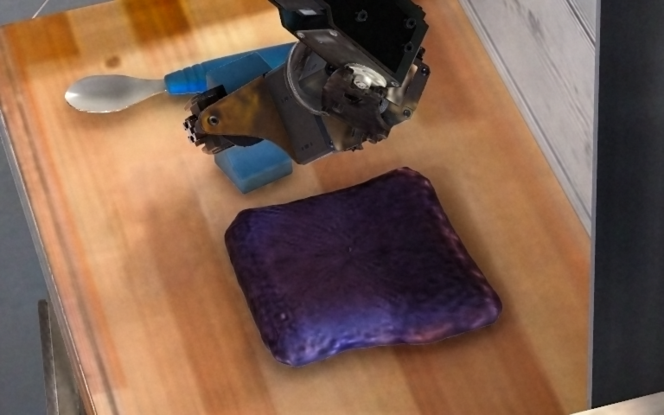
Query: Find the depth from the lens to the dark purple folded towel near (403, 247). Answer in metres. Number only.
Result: 1.20
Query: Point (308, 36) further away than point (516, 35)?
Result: no
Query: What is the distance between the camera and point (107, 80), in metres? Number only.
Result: 1.33
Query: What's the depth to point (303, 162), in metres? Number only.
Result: 1.19
